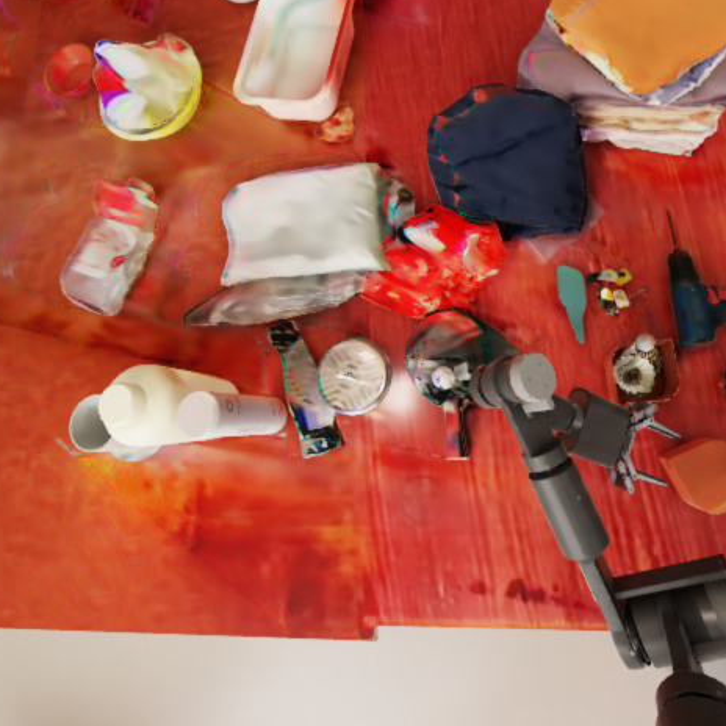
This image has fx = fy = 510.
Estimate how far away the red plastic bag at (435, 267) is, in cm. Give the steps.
Real size ≈ 20.9 cm
Opposite edges: (406, 316), (466, 217)
Size in pixels = √((466 − 406)² + (316 − 217)²) = 116 px
Distance = focal length × real size ÷ size in pixels = 510 × 20.9 ÷ 116 = 91.9 cm
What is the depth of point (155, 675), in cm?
164.7
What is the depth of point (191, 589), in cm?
92.6
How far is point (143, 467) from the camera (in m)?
1.002
